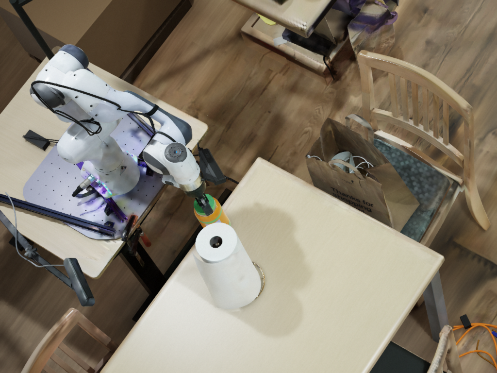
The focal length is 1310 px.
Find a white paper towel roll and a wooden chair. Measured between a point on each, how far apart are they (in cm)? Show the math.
White paper towel roll: pixel (223, 244), depth: about 410.9 cm
Wooden chair: pixel (430, 190), depth: about 468.2 cm
Gap across the image: about 74.7 cm
Depth gap = 468.2 - 410.9 = 57.3 cm
Straight-line distance = sqrt(gap across the image^2 + depth gap^2) = sqrt(74.7^2 + 57.3^2) = 94.1 cm
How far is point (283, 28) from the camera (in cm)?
557.0
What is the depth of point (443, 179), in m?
4.689
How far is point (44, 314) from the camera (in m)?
5.355
